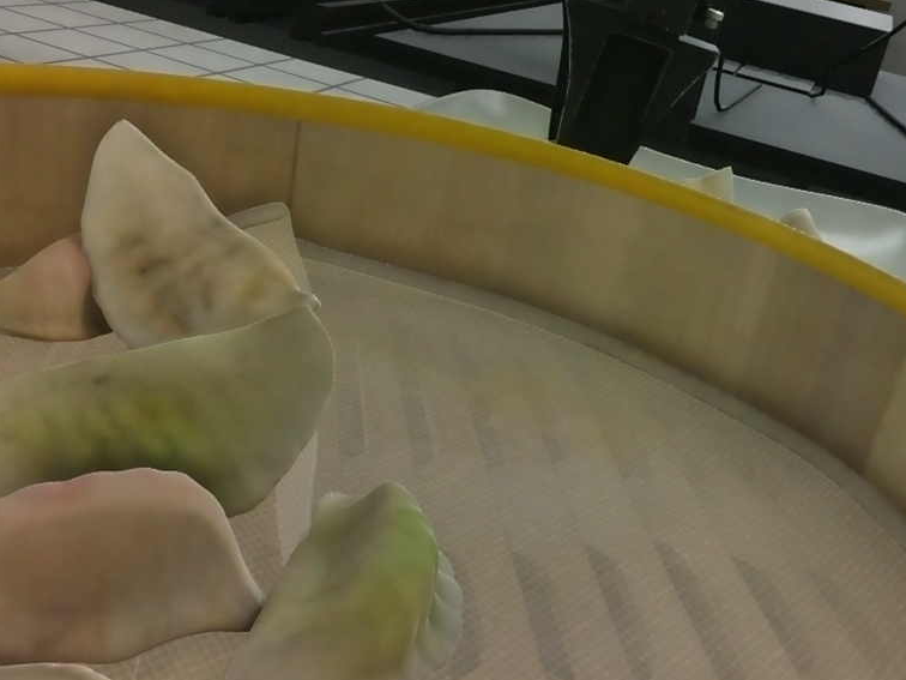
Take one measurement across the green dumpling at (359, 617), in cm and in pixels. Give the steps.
Actual span ≈ 2.7 cm
Edge pixels: (280, 573), (444, 665)
Apparent span = √((444 − 280)² + (665 − 573)²) = 188 px
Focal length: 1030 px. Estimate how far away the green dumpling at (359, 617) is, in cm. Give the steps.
Depth = focal length × actual span / apparent span = 1030 × 2.7 / 188 = 14.8 cm
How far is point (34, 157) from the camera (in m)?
0.22
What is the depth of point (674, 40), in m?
0.35
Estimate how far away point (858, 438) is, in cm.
21.4
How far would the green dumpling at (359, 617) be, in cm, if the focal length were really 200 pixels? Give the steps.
Depth = focal length × actual span / apparent span = 200 × 2.7 / 188 = 2.9 cm
